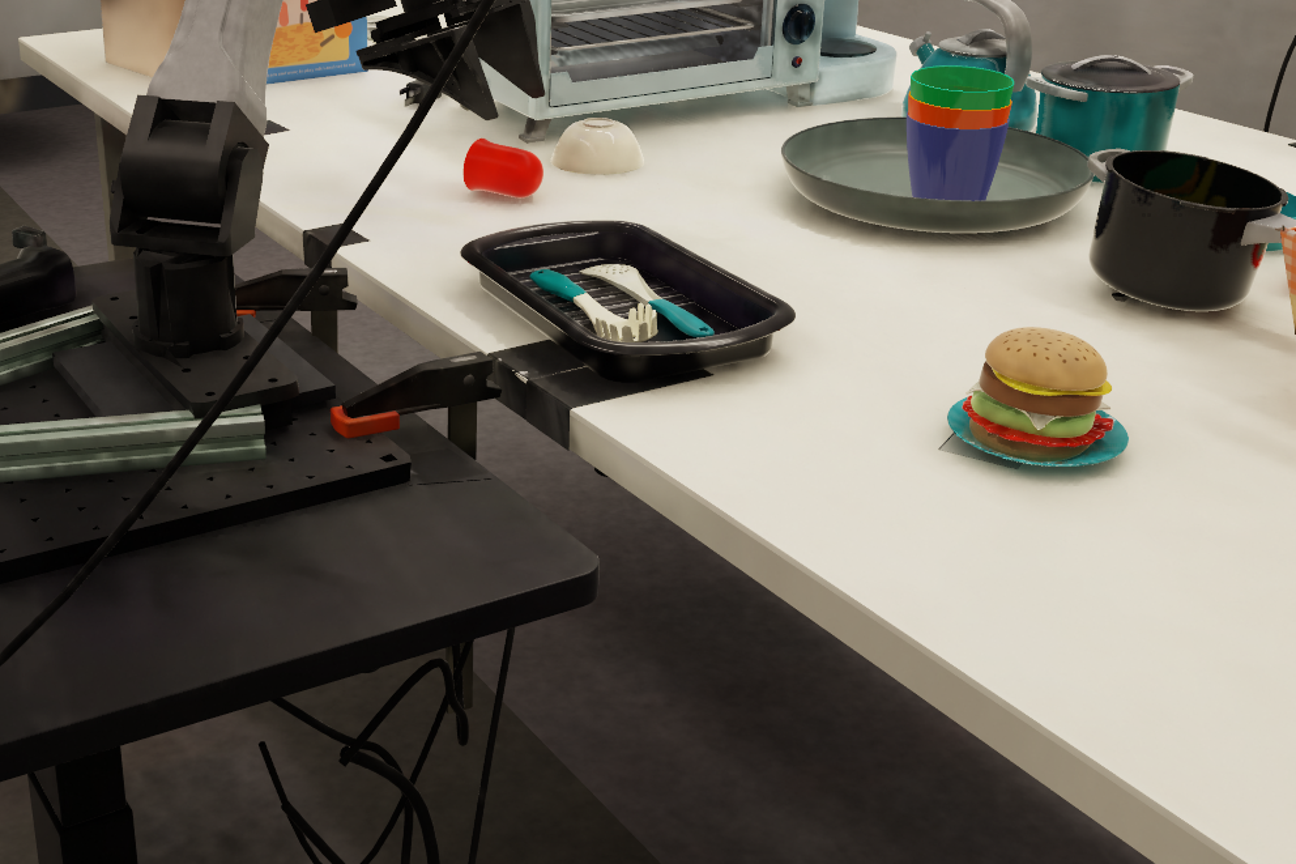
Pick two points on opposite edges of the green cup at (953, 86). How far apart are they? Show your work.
Physical span ≈ 7.5 cm
Endpoints: (910, 83), (1012, 91)
Apparent span = √((1012 - 910)² + (91 - 83)²) = 102 px
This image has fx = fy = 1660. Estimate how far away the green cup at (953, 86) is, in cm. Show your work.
Distance from the camera = focal length · physical span / apparent span = 1660 · 7.5 / 102 = 122.1 cm
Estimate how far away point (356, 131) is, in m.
1.589
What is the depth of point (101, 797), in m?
1.091
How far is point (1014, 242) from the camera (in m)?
1.278
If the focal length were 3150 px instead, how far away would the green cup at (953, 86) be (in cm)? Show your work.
Distance from the camera = focal length · physical span / apparent span = 3150 · 7.5 / 102 = 231.6 cm
